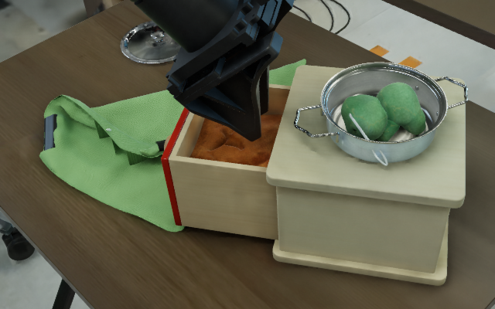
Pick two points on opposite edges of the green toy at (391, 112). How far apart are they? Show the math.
True span ≈ 6.2 cm
Edge pixels: (345, 127), (419, 104)
Apparent span = sqrt((419 - 345)^2 + (127 - 104)^2) = 77 px
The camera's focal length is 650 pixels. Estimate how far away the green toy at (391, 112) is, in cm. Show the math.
Depth = focal length * true span / apparent span = 650 * 6.2 / 77 = 52.3 cm
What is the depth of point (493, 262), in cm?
57.2
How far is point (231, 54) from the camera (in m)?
0.49
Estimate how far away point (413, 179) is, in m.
0.50
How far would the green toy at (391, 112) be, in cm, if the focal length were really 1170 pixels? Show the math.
Depth = focal length * true span / apparent span = 1170 * 6.2 / 77 = 94.2 cm
